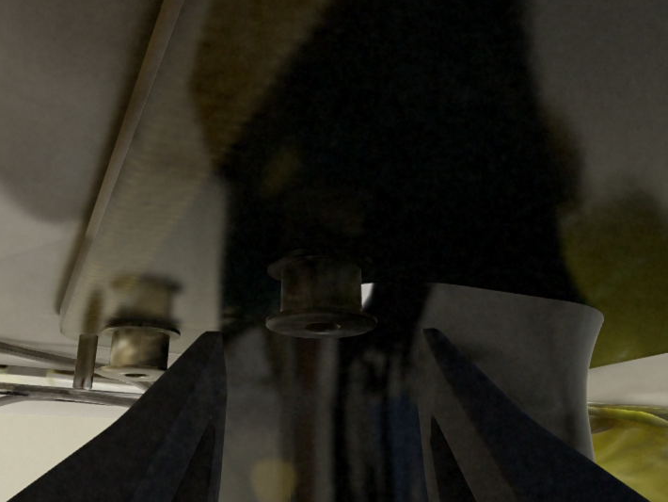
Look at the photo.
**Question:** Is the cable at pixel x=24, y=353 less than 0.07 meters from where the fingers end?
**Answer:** nope

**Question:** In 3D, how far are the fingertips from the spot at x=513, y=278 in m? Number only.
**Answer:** 0.045

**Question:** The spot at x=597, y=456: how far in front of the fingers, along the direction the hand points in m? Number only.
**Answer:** 0.166

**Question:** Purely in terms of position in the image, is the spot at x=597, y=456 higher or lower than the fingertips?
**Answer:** lower

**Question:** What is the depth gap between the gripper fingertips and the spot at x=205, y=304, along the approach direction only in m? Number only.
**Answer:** 0.033

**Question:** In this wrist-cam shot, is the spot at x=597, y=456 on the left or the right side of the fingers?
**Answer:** right

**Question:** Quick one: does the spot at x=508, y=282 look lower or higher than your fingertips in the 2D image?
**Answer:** higher

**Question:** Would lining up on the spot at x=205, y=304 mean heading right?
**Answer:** nope

